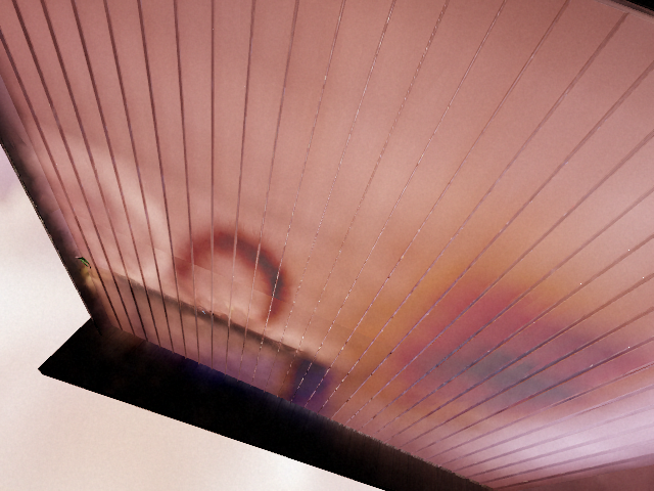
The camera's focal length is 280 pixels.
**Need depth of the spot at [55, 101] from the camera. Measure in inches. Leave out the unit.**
42.4

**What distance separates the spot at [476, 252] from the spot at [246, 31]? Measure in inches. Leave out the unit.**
38.5

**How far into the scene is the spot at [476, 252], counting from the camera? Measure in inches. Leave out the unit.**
38.5

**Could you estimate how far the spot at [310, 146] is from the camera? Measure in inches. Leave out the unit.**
35.9

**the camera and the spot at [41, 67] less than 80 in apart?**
Yes.

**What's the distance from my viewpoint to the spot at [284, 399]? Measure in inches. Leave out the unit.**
87.8

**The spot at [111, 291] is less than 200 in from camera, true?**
Yes.

